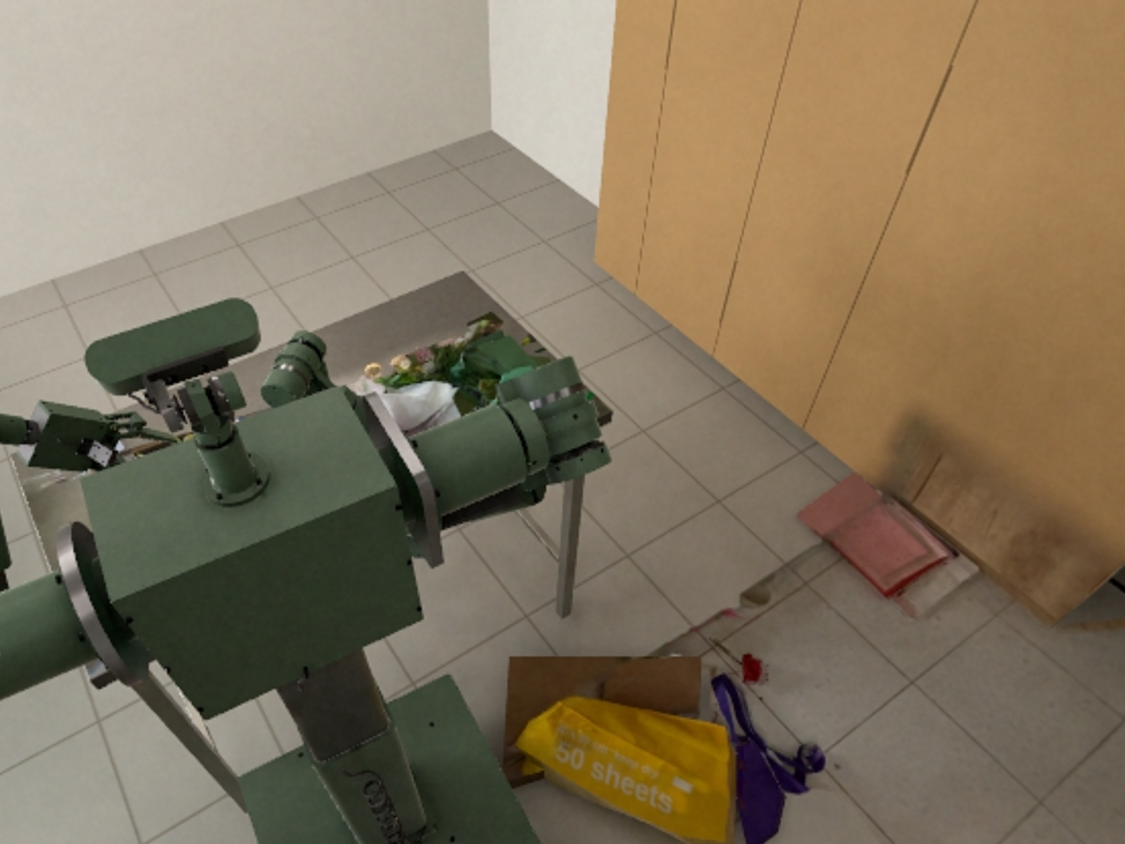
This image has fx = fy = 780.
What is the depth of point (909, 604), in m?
2.38
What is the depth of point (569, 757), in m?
1.98
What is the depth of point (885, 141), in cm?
208.8
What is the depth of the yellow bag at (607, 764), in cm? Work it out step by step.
True span ≈ 56.5 cm
Opposite edges: (516, 746), (735, 791)
Span in the image = √((735 − 516)² + (791 − 746)²) = 224 px
Depth = focal length × true span / span in the image = 780 × 56.5 / 224 = 196.7 cm
